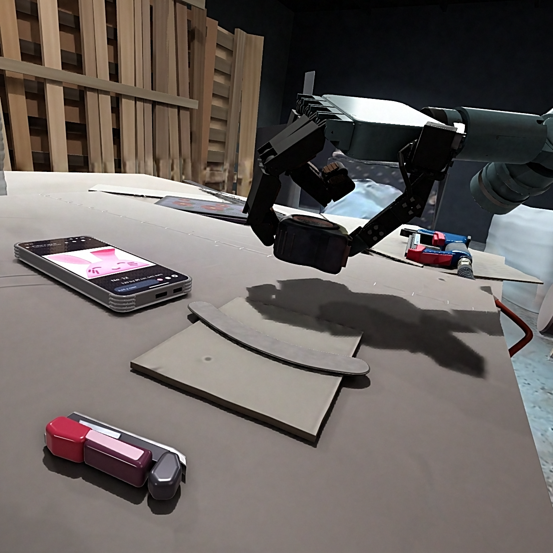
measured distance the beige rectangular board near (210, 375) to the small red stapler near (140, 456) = 7.2 centimeters
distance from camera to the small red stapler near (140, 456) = 14.5 centimeters
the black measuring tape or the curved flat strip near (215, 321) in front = the curved flat strip
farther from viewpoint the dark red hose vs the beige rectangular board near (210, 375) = the dark red hose
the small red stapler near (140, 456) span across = 1.9 centimeters
